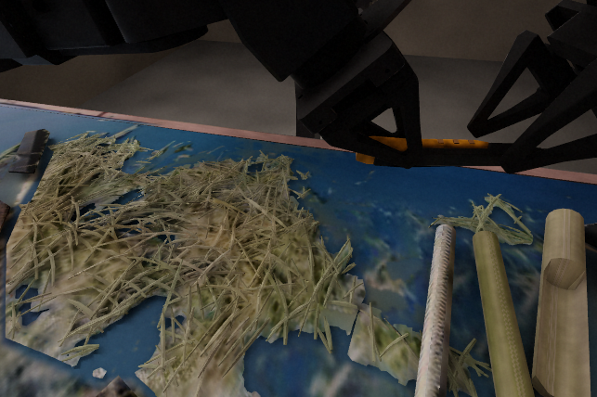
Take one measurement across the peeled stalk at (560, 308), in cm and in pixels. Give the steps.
True size ≈ 3.8 cm
Edges: (537, 309), (587, 307)
Size in pixels = √((587 - 537)² + (309 - 307)²) = 50 px
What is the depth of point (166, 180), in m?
0.421
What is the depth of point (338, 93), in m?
0.192
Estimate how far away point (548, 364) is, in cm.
24.2
